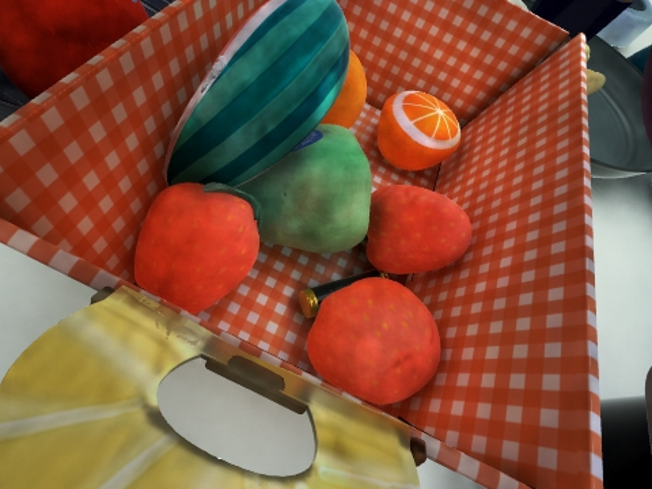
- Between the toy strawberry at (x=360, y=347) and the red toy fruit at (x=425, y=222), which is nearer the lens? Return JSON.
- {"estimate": "toy strawberry"}
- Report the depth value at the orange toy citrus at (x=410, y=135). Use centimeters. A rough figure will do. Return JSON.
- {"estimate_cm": 22}
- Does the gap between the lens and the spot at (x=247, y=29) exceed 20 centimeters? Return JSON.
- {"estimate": false}
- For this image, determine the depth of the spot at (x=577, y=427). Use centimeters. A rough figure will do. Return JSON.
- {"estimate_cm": 10}
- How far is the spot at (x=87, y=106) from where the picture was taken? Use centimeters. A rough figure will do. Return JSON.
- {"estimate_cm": 11}
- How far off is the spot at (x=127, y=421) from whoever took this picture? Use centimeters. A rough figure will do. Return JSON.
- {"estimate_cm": 6}
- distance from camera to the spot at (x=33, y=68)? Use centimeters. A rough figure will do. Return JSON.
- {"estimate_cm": 16}
